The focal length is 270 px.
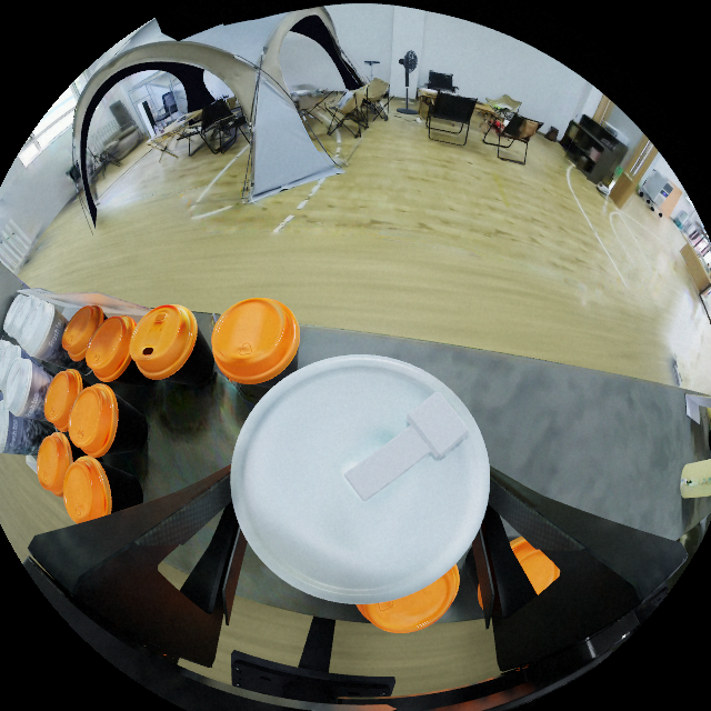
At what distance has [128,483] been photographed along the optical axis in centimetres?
22.3

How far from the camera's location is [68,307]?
1.198ft

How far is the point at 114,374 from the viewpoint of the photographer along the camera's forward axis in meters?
0.226

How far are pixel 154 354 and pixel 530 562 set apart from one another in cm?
39.6

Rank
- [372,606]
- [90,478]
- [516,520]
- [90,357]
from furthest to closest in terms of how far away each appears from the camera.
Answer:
[90,357]
[90,478]
[372,606]
[516,520]

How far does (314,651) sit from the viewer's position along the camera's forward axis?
8.83 inches

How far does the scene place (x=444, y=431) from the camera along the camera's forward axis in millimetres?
72

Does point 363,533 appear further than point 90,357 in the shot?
No

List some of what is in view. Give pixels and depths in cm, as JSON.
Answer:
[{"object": "black cup", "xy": [126, 438], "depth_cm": 22.8}]

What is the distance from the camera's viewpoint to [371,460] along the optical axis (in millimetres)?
71

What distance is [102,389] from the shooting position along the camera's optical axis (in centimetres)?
21.7

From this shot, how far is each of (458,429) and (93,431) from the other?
33.2cm

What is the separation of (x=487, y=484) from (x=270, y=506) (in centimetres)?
6.4

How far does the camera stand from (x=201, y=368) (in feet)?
0.922

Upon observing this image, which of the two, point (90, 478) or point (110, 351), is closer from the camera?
point (90, 478)

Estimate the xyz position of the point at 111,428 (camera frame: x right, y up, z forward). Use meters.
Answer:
(-0.264, -0.079, 0.202)

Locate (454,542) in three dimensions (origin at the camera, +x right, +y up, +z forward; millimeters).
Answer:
(29, -55, 62)

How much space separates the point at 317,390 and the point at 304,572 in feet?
0.187
